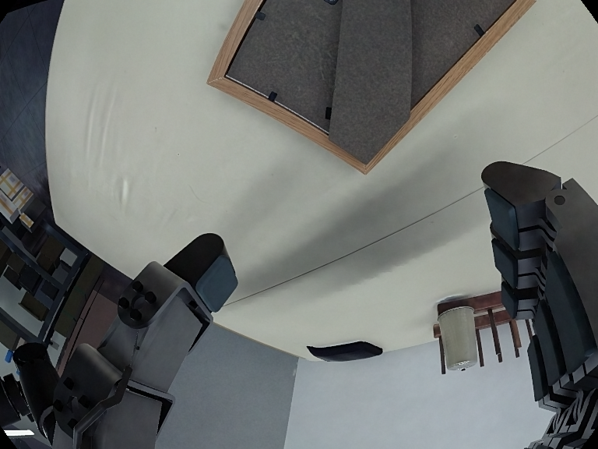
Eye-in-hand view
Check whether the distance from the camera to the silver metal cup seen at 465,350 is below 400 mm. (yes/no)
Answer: yes
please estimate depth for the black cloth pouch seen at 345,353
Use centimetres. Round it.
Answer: 51 cm
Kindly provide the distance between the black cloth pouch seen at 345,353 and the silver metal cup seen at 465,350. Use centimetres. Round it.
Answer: 31 cm
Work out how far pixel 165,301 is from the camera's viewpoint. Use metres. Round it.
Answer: 0.07 m
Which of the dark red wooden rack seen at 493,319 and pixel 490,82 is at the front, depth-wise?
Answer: pixel 490,82
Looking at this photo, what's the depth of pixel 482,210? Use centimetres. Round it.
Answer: 20 cm
